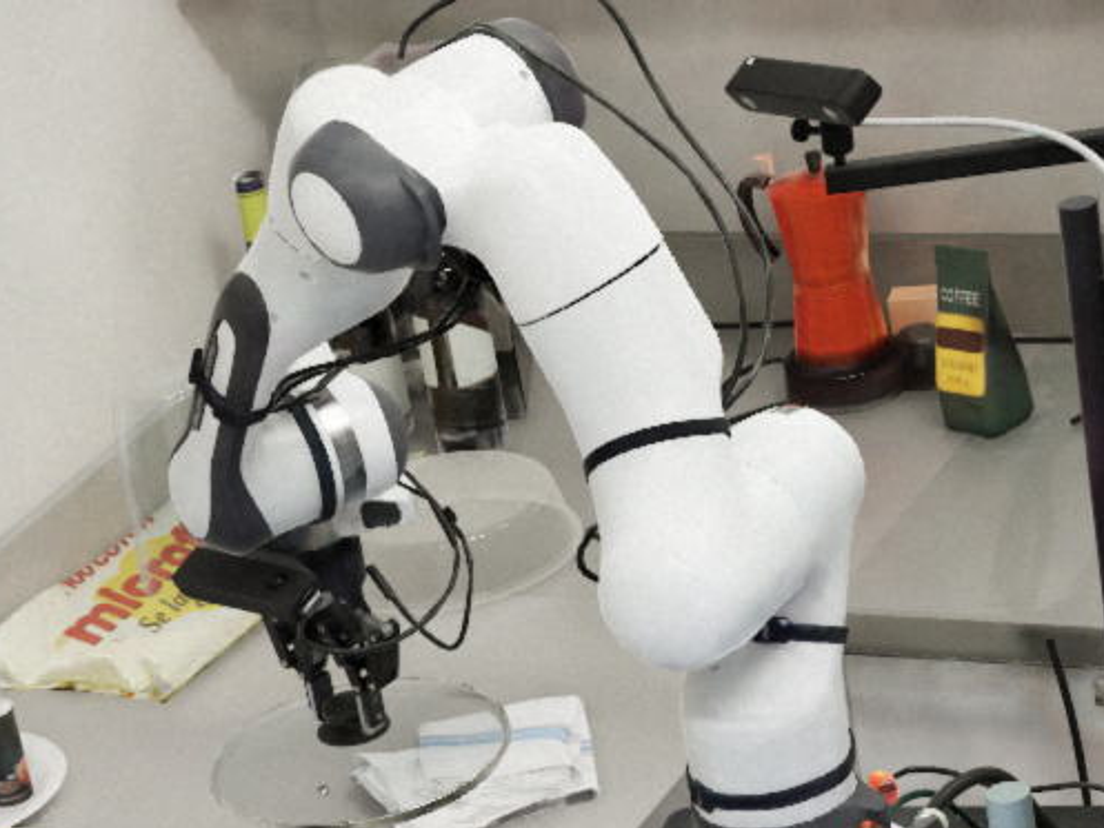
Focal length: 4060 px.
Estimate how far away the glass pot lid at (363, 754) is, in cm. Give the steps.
Actual span ≈ 24.6 cm
Edges: (211, 793), (508, 719)
Span in the image = √((508 - 211)² + (793 - 719)²) = 306 px
Distance from the camera = focal length × actual span / span in the image = 4060 × 24.6 / 306 = 326.4 cm
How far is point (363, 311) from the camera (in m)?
2.848
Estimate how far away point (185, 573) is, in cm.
314.0
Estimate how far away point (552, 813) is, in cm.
342.3
